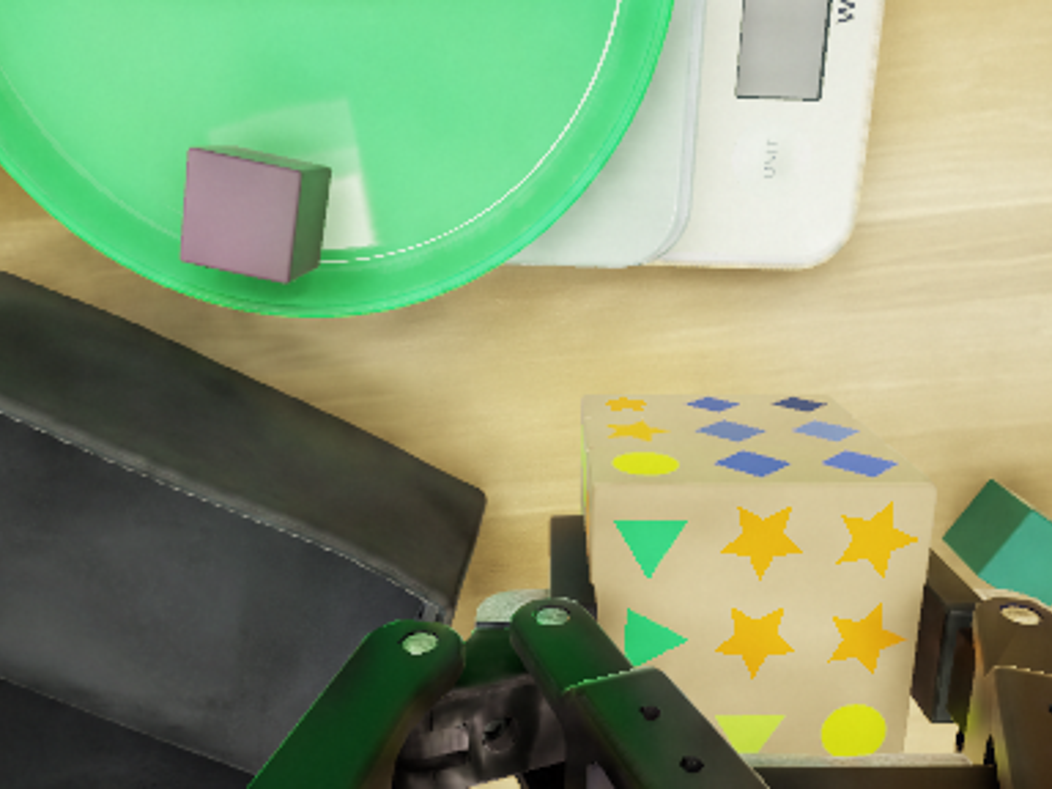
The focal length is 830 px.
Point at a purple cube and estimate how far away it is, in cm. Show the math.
Pixel: (250, 234)
Opposite edges: (184, 202), (326, 226)
Size in the image = sqrt((326 - 184)**2 + (226 - 202)**2) = 144 px
Actual size ~ 3.4 cm
Depth = focal length * actual size / size in the image = 830 * 3.4 / 144 = 19.6 cm
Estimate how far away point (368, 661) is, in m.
0.11
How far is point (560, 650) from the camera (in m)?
0.11
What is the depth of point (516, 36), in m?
0.20
